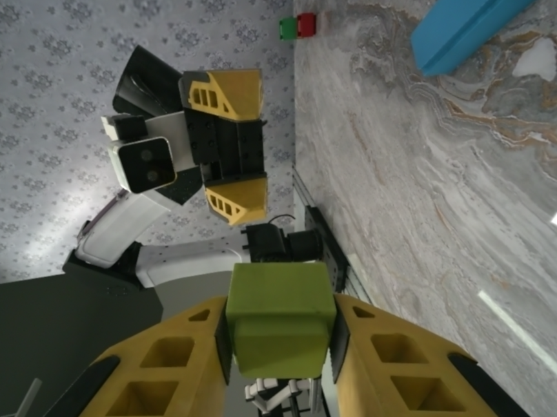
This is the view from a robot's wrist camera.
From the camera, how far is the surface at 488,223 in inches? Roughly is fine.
Around 7 inches.

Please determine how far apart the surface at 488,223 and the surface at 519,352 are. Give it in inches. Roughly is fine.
About 3 inches.

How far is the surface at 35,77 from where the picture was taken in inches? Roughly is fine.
Depth: 22 inches.

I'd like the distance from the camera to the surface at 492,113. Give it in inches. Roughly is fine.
6 inches, roughly.

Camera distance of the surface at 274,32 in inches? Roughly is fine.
About 23 inches from the camera.

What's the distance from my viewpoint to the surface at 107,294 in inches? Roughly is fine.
17 inches from the camera.

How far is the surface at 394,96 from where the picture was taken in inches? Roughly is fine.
Roughly 10 inches.

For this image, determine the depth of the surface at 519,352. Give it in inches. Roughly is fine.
Around 6 inches.

